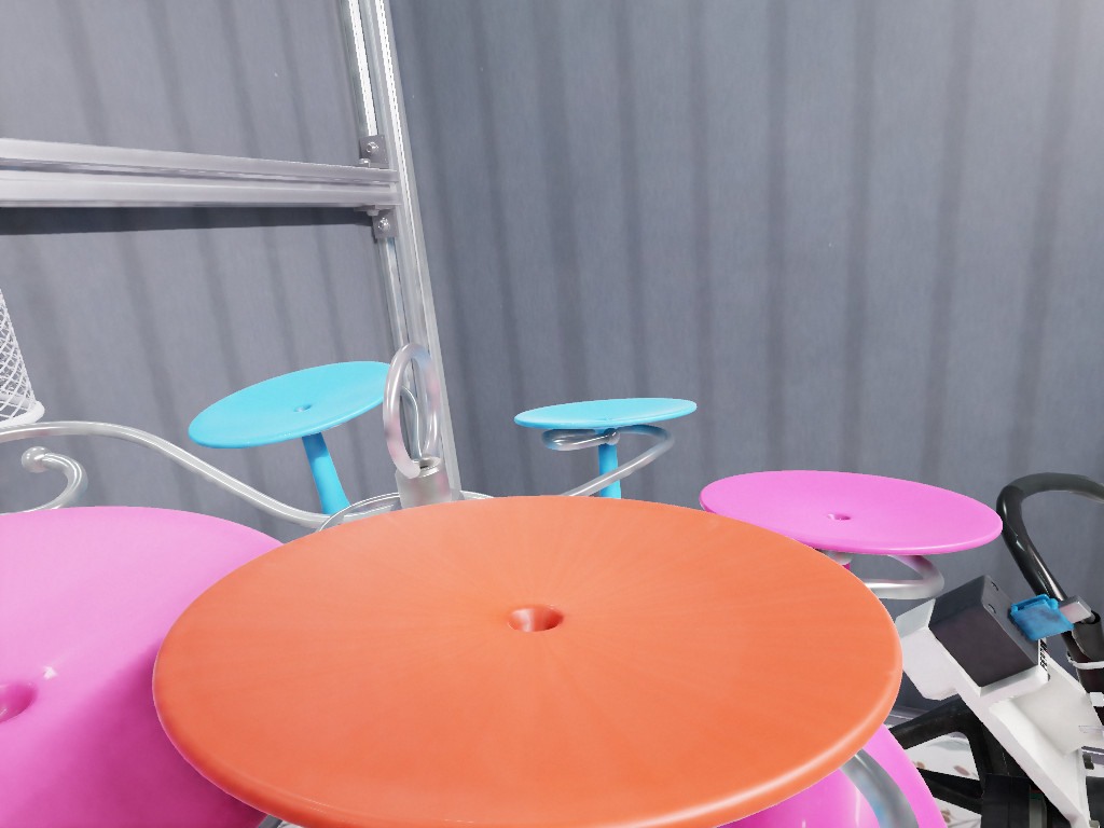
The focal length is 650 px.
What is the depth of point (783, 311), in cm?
51.8
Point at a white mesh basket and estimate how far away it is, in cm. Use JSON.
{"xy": [38, 413], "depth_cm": 24.5}
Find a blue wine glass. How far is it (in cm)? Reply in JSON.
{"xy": [245, 412], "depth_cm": 24.1}
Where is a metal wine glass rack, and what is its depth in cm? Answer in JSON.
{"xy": [419, 480], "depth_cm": 15.9}
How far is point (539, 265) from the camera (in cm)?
59.1
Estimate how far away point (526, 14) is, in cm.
53.1
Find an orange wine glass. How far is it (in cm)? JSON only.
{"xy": [524, 653], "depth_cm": 6.7}
